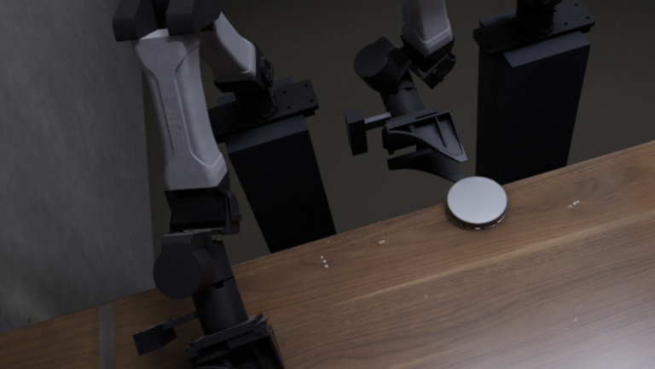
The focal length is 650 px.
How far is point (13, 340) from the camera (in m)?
0.918
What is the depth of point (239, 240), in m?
2.035
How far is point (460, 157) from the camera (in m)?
0.927
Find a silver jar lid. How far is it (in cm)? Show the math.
Position in the image: (470, 208)
Endpoints: (446, 203), (507, 203)
Span in pixels = 507 - 446 = 61 px
True span ≈ 8.4 cm
Depth = focal length * true span / span in pixels = 650 * 8.4 / 61 = 89.5 cm
